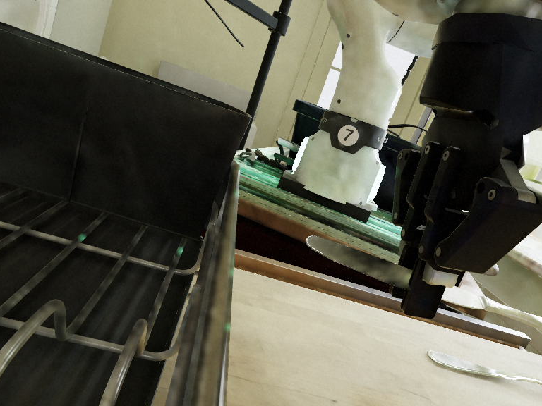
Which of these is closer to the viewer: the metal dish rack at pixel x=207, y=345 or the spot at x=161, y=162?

It looks like the metal dish rack at pixel x=207, y=345 is nearer.

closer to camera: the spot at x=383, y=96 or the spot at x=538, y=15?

The spot at x=538, y=15, I think.

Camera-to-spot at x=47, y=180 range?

Estimated at 28 centimetres.

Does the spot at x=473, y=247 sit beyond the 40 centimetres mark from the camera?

No

